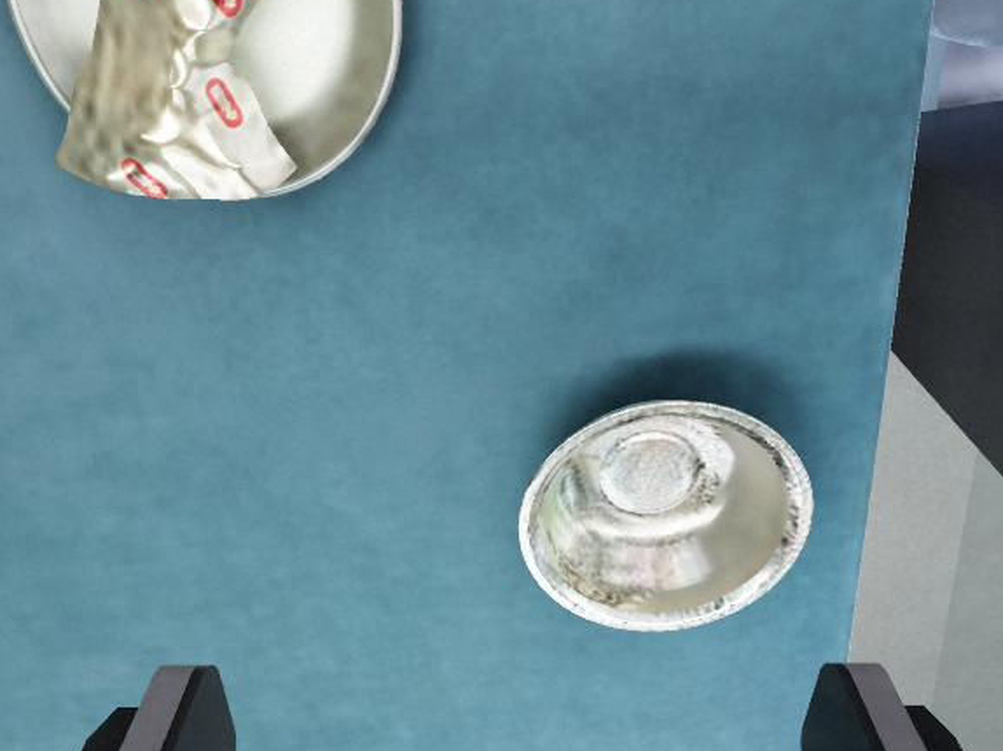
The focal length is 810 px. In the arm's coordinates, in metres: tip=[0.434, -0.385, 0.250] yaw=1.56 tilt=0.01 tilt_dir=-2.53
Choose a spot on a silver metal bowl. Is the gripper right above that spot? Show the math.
Silver metal bowl: at (708, 495)
Going straight down, the gripper lands at: (513, 200)
Gap right in the picture: about 0.099 m
Gap up in the picture: about -0.147 m
Picture right, in the arm's axes = (cos(yaw), sin(yaw)) = (cos(1.56), sin(1.56)) = (0.011, 1.000)
Picture up, in the arm's axes = (-sin(yaw), cos(yaw)) = (-1.000, 0.011)
Move = gap right * picture right + gap up * picture up = 0.099 * (0.011, 1.000) + (-0.147) * (-1.000, 0.011) = (0.148, 0.097) m
Goal = tip + move = (0.434, -0.385) + (0.148, 0.097) = (0.582, -0.288) m
Distance to move = sqrt(0.148^2 + 0.097^2) = 0.177 m
Lined up (within 0.02 m)? 0.177 >= 0.02, so no
